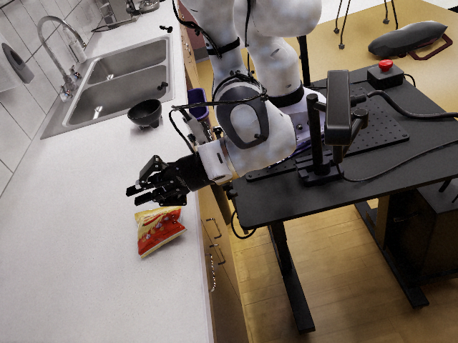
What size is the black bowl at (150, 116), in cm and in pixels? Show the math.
Real span ~ 11.1 cm
Opposite edges: (128, 117), (161, 112)
Apparent span = sqrt((161 - 128)**2 + (117 - 112)**2) = 33 px
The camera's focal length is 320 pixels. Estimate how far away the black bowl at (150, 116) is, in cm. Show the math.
Distance from the camera = focal length * real span / apparent span = 320 * 11.1 / 33 = 107.6 cm
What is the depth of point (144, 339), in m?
0.558
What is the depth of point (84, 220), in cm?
82.9
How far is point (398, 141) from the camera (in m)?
0.856
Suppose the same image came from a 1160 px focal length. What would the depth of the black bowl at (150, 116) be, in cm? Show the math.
Distance from the camera = focal length * real span / apparent span = 1160 * 11.1 / 33 = 390.2 cm
